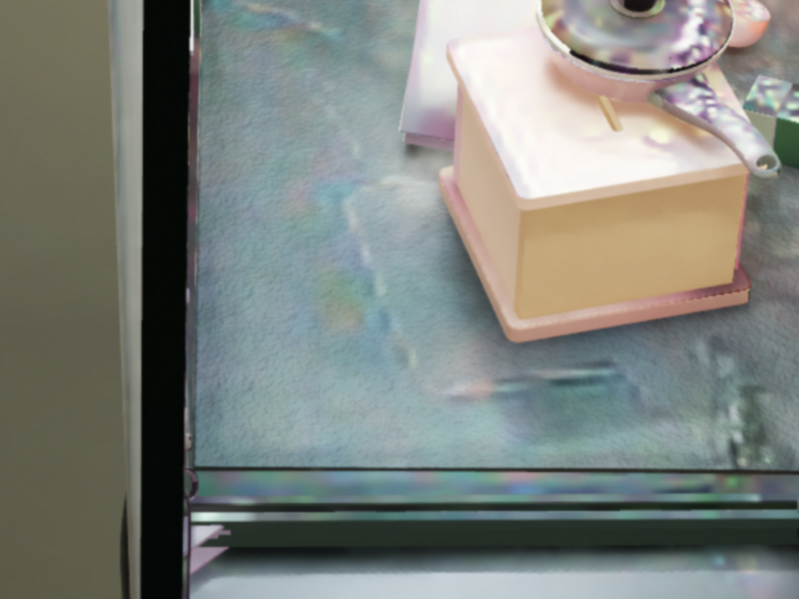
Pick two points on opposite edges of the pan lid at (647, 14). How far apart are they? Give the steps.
Physical size ≈ 11.3 cm
Endpoints: (536, 14), (733, 14)
Size in the image = 733 − 536 = 197 px
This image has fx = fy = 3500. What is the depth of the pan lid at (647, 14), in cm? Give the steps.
Distance = focal length × physical size / size in the image = 3500 × 11.3 / 197 = 200.8 cm
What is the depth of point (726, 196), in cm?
199.0
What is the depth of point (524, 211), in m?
1.961
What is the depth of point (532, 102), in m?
2.010
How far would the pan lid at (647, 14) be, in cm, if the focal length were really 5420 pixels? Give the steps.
Distance = focal length × physical size / size in the image = 5420 × 11.3 / 197 = 310.9 cm
